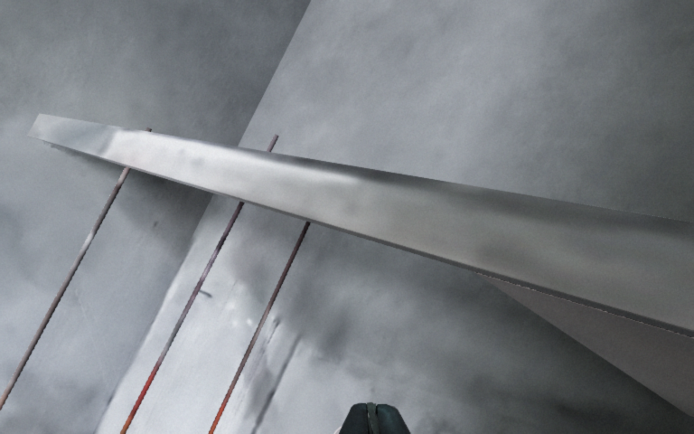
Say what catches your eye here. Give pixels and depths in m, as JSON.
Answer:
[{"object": "thin reddish-brown rod", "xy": [127, 420], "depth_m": 1.170}, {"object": "long straight board", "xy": [593, 268], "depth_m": 0.399}]

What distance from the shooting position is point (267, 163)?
0.723 m

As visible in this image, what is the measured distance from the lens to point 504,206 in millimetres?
467

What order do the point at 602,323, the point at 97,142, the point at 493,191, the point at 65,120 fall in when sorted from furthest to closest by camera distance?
the point at 65,120 > the point at 97,142 > the point at 493,191 > the point at 602,323

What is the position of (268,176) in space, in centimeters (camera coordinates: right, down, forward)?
(-9.0, -4.6, 70.9)

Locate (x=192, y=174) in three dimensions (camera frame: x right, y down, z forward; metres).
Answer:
(-0.211, -0.057, 0.843)

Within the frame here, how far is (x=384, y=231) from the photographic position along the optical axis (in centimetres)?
54.3

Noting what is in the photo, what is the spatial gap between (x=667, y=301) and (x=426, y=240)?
0.631 ft

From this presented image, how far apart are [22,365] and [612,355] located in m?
0.932

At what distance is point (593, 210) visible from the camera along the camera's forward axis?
0.417 m

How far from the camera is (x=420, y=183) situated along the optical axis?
1.765 feet

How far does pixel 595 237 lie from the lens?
407 millimetres

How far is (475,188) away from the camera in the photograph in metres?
0.494

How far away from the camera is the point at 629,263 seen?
15.14 inches

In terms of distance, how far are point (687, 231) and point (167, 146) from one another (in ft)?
2.460

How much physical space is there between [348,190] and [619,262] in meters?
0.277

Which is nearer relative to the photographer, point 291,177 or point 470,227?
point 470,227

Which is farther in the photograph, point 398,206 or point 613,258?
point 398,206
